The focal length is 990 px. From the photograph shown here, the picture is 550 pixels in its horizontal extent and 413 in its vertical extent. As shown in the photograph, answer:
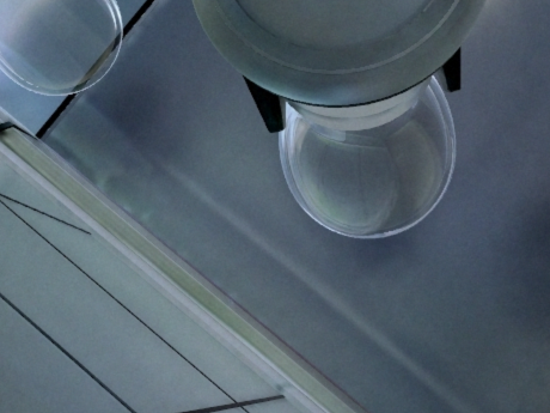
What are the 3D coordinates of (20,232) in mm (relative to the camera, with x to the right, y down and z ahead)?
(-69, 7, 269)

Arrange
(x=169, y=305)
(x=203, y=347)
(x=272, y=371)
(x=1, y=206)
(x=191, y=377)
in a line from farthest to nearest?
(x=272, y=371)
(x=169, y=305)
(x=203, y=347)
(x=1, y=206)
(x=191, y=377)

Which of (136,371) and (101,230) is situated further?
(101,230)

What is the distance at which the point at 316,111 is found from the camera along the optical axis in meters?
0.236

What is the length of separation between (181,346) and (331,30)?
13.3cm

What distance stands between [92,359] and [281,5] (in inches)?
3.09

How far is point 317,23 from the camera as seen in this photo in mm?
194

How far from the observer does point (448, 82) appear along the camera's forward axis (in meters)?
0.255

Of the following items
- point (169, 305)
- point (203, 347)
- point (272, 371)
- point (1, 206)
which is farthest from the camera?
point (272, 371)

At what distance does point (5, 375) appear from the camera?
143 millimetres

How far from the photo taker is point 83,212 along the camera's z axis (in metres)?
0.426

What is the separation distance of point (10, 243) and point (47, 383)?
94mm

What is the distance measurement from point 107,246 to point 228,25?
21.0 cm

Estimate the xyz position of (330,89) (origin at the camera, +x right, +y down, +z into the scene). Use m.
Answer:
(0.011, -0.023, 0.195)

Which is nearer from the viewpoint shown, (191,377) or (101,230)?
(191,377)

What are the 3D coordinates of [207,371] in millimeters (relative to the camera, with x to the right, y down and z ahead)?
(-20, 48, 288)

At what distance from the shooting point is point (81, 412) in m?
0.154

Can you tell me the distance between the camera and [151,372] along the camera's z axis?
0.224 meters

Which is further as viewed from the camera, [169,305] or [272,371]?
[272,371]

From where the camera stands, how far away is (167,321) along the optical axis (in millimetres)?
325

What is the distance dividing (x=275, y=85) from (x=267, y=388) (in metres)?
0.182

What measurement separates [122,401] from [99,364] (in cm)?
1.7

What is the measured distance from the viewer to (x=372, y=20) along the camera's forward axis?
0.632 feet
